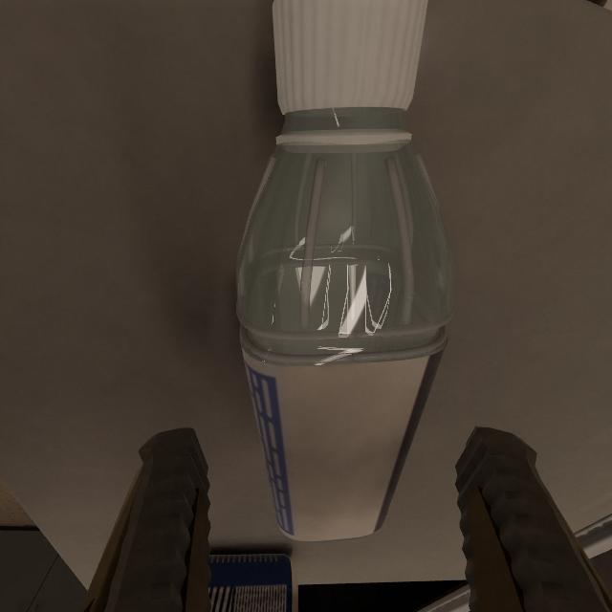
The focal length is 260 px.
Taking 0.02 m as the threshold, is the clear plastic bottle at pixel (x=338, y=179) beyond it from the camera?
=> Yes
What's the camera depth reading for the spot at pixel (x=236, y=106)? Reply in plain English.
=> The camera is separated from the spot at pixel (x=236, y=106) by 0.083 m.
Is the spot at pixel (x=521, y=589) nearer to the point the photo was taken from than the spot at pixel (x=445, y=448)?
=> Yes
